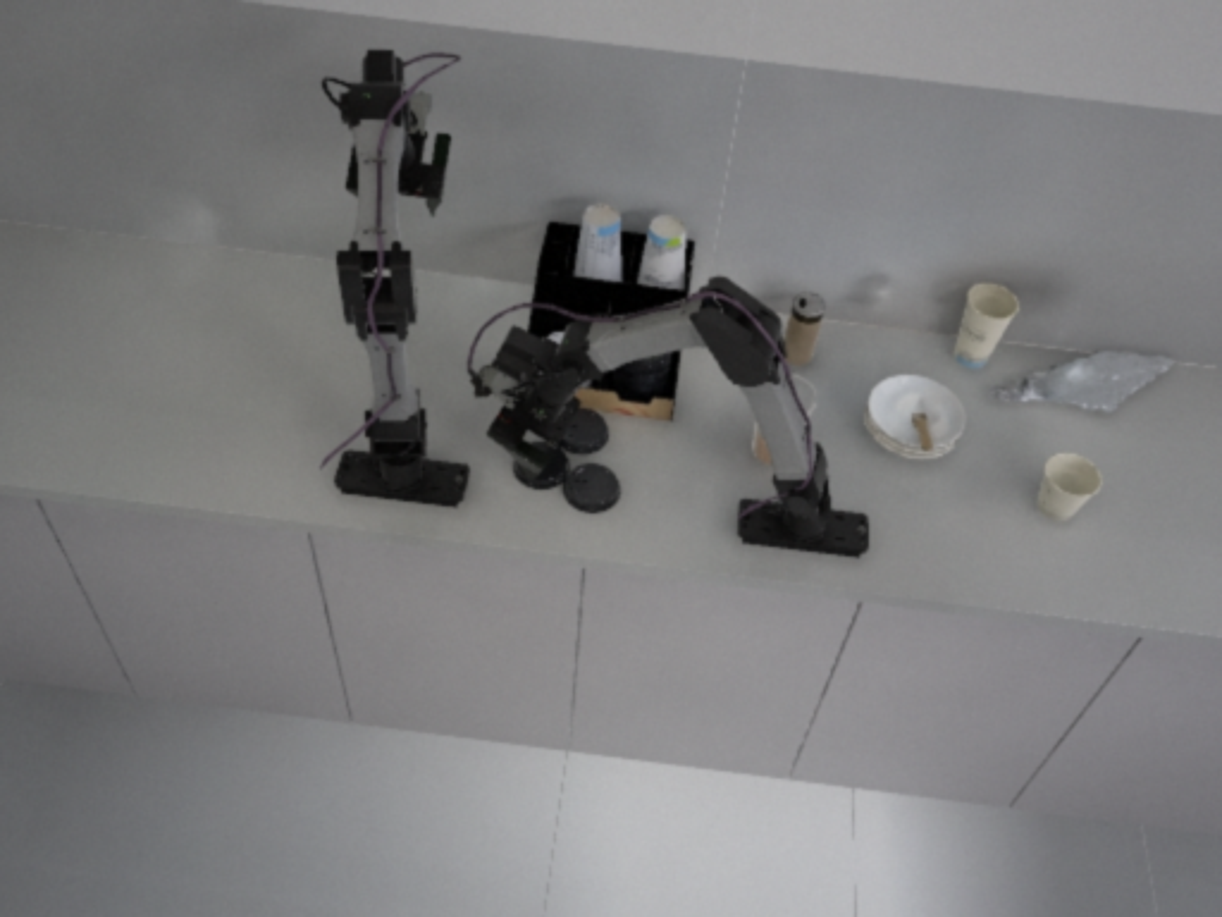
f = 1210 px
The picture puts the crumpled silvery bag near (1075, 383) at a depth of 2.09 m.
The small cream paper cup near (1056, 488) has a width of 0.11 m.
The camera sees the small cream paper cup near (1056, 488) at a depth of 1.85 m.
